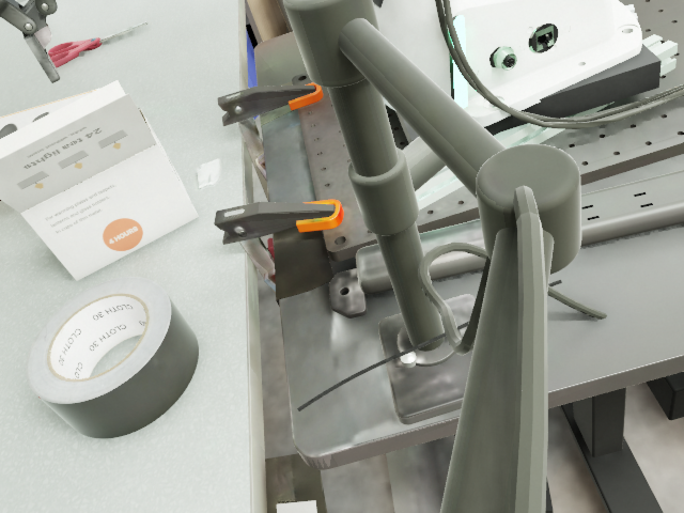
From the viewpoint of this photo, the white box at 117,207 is 0.594 meters away.
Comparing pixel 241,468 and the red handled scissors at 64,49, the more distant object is the red handled scissors at 64,49.
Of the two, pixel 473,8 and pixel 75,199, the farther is pixel 75,199.
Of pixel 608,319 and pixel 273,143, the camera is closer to pixel 608,319.
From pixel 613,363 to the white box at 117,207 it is 0.435 meters.
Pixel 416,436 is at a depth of 0.412 meters.
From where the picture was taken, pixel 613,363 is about 0.401 meters away.
